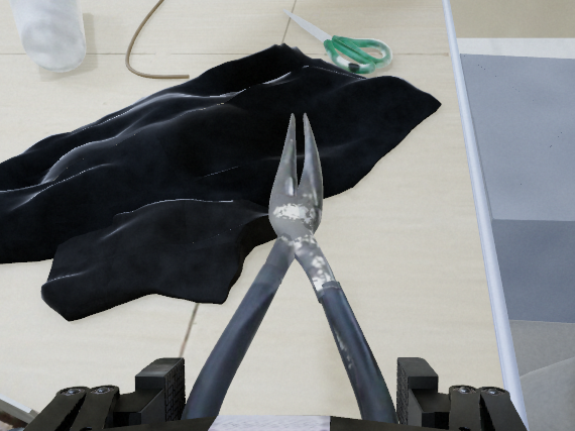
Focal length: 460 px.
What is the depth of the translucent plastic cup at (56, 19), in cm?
42.6
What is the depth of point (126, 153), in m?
0.32
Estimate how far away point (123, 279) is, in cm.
28.0
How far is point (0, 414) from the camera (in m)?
0.23
